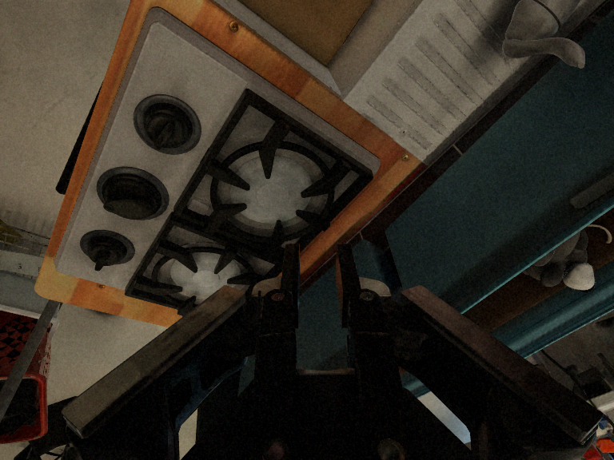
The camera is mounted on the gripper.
Operator: How far apart are the fingertips and the stove knob at (163, 118)? Report lengths in millimeters. Return JSON.
Robot: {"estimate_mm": 167}
Operator: Quick one: lateral offset from the jaws to the faucet handle? Report lengths in millimeters. Return JSON. Count left as positive.
Robot: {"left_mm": -139}
Operator: To point the jaws dead-on at the spot at pixel (312, 73), how much should they move horizontally and vertically in the gripper's frame? Report lengths in millimeters. Return JSON. Positive means left and up.
Robot: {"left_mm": 1, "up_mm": 77}
